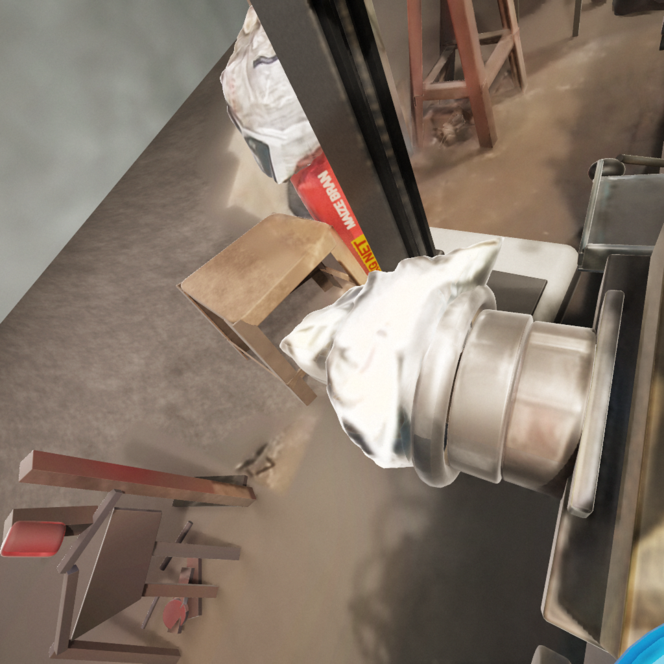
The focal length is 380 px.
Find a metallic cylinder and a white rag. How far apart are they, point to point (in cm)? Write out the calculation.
Metallic cylinder: pixel (508, 366), depth: about 20.8 cm
White rag: pixel (372, 375), depth: about 22.0 cm
Difference in the image plane: about 7.4 cm
Depth difference = 22.0 - 20.8 = 1.2 cm
Distance = sqrt(difference in the image plane^2 + depth difference^2) = sqrt(7.4^2 + 1.2^2) = 7.5 cm
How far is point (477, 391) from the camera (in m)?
0.211
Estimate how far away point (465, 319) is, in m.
0.220
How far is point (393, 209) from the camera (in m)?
0.753
